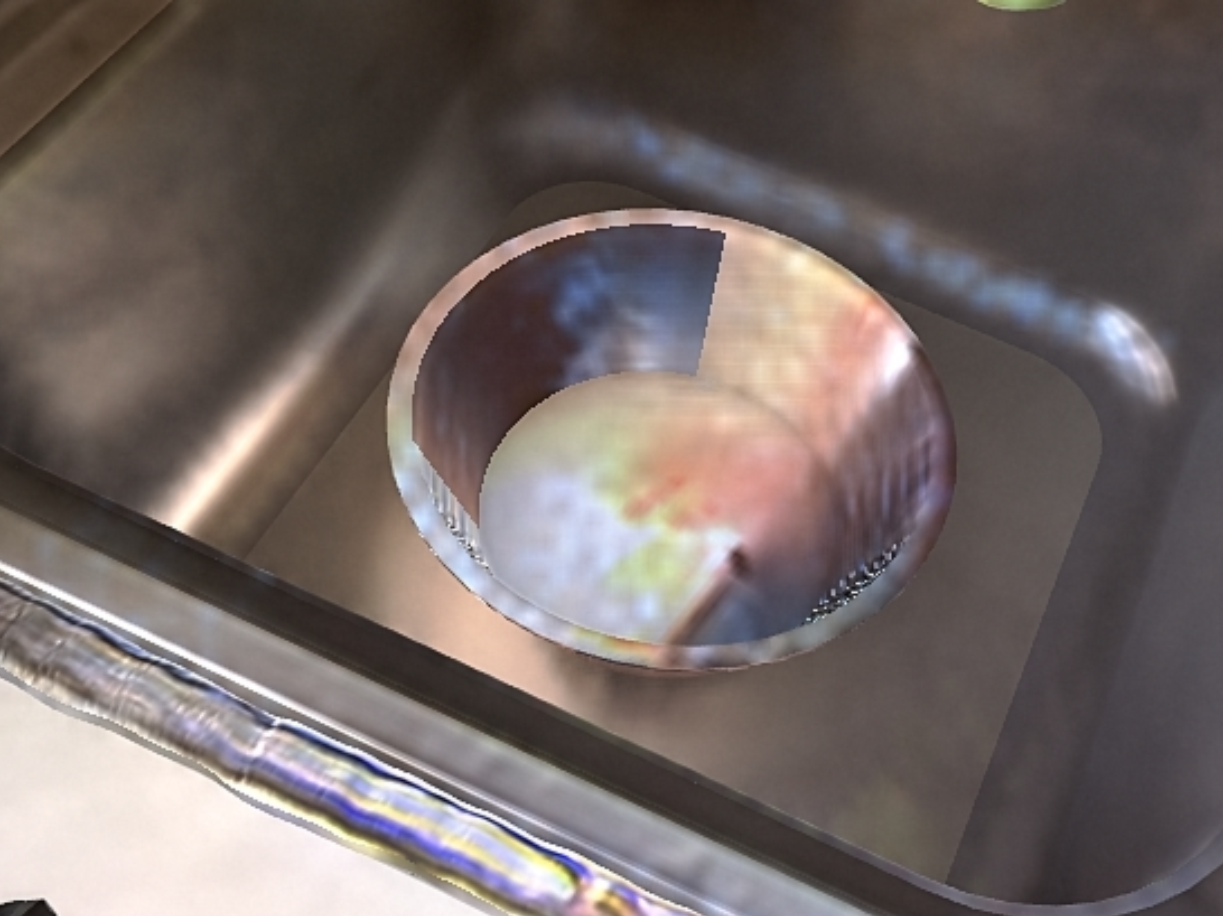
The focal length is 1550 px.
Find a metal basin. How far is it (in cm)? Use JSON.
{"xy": [800, 446], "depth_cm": 60.9}
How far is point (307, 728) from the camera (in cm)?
32.4
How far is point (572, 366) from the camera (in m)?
0.61
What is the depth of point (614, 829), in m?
0.32
